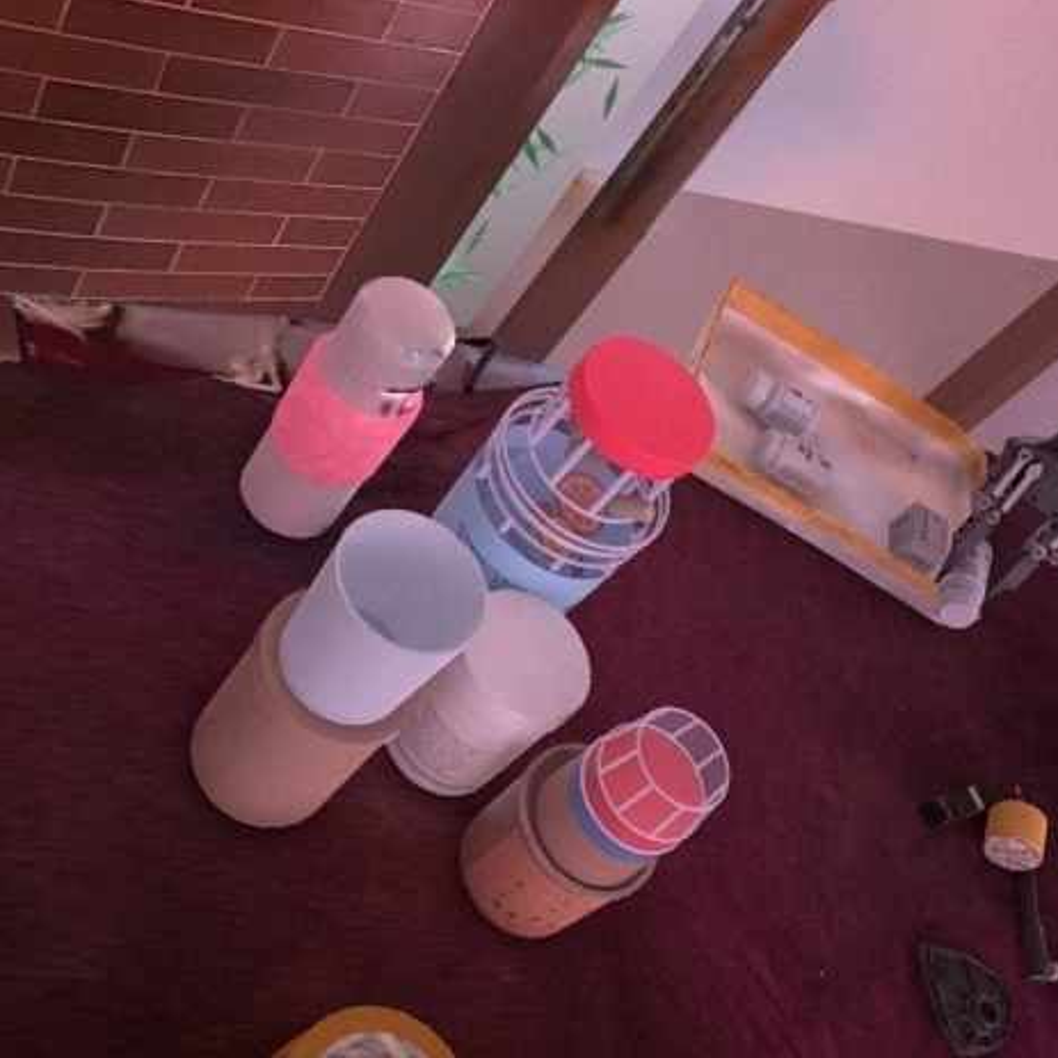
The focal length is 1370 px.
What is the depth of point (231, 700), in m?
0.697
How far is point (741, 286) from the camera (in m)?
1.167
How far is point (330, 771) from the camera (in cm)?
69.1
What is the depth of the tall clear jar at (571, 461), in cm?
77.8
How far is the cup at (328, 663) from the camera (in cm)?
67.7
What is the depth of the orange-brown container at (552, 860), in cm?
73.6
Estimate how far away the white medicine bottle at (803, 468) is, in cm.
115.7
